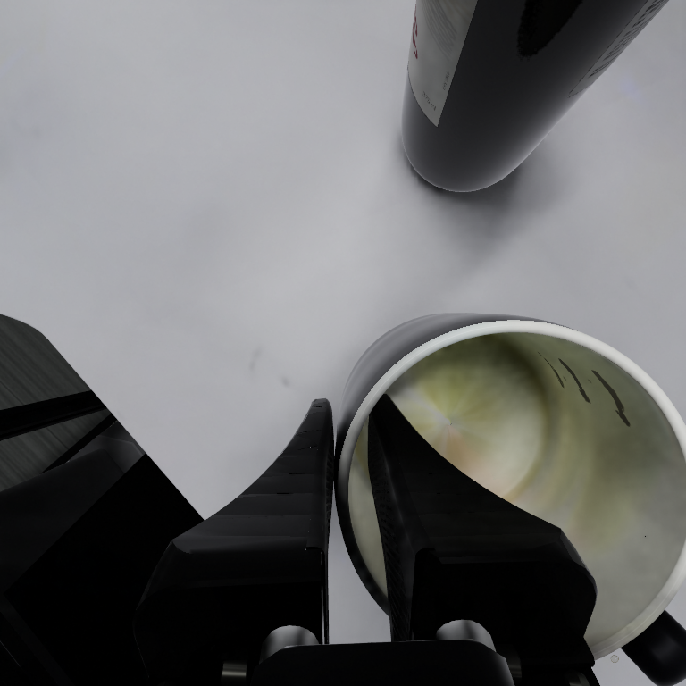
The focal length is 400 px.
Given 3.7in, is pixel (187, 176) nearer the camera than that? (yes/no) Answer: No.
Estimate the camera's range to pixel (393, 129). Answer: It's roughly 19.3cm from the lens.
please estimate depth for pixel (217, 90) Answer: 19.8cm.
